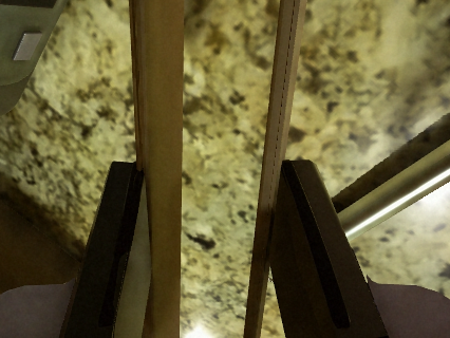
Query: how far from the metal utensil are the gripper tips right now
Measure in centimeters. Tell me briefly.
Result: Distance from the claw tips to the metal utensil is estimated at 17.7 centimetres.
